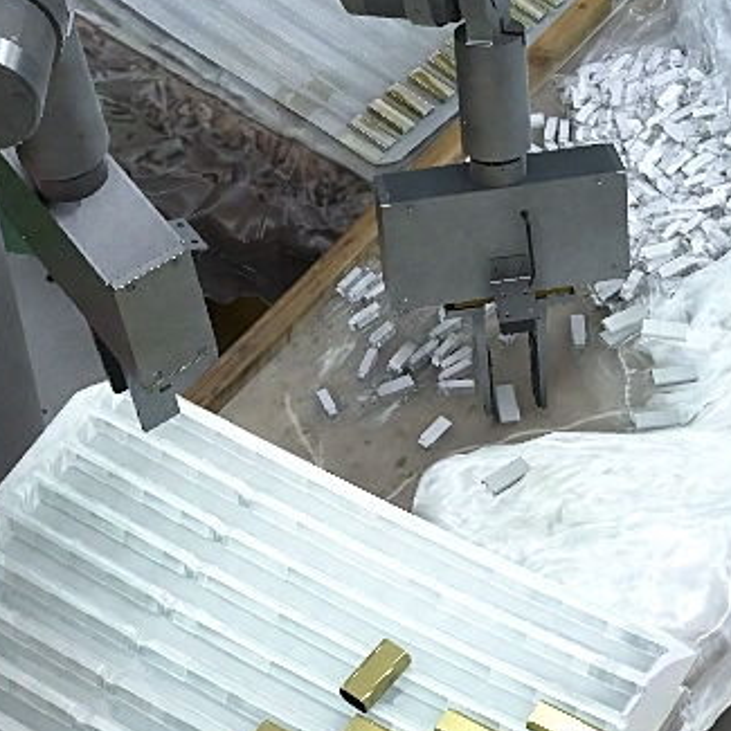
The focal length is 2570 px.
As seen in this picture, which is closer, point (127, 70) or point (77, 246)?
point (77, 246)

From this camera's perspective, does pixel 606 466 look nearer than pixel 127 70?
Yes

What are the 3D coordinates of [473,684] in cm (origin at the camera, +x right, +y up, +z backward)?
(6.0, -17.6, -142.0)

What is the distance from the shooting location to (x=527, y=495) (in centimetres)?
166.9

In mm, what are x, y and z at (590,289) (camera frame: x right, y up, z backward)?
(164, 56, -1878)

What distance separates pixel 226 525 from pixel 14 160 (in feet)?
0.914

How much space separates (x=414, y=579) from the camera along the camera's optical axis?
4.772 feet

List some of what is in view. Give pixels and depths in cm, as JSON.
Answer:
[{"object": "gold tube", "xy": [358, 696], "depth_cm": 139.4}]

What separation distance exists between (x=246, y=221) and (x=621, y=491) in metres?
0.641

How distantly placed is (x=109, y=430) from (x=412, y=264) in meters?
0.289

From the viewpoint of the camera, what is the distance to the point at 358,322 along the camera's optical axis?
1.866m

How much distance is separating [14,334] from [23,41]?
94.4 centimetres

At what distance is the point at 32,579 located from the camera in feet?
4.772

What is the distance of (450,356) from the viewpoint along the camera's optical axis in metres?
1.842

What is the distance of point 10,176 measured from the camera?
132.8 cm

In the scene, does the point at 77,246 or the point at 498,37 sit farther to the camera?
the point at 498,37

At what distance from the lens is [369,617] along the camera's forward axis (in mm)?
1447

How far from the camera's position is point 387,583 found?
1.463m
